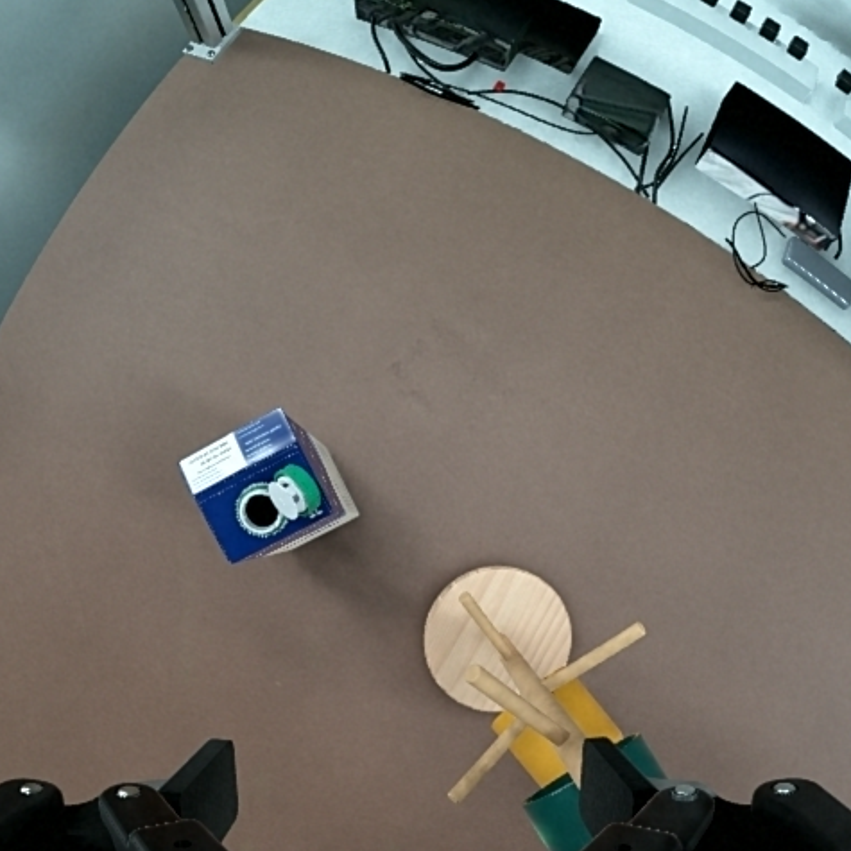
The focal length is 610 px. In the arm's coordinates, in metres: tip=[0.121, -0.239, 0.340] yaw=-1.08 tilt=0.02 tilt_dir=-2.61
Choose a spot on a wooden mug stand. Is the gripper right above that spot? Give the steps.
Wooden mug stand: pixel (491, 627)
Where the gripper would land: (413, 590)
Gap right in the picture ≈ 0.055 m
Gap up in the picture ≈ -0.012 m
Picture right, in the arm's axes = (cos(yaw), sin(yaw)) = (cos(-1.08), sin(-1.08)) = (0.471, -0.882)
Picture up, in the arm's axes = (-sin(yaw), cos(yaw)) = (0.882, 0.471)
Move = gap right × picture right + gap up × picture up = 0.055 × (0.471, -0.882) + (-0.012) × (0.882, 0.471) = (0.015, -0.054) m
Target = tip + move = (0.121, -0.239) + (0.015, -0.054) = (0.136, -0.293) m
Distance to move = √(0.015² + (-0.054)²) = 0.056 m
Lined up (within 0.02 m)? 0.056 ≥ 0.02, so no
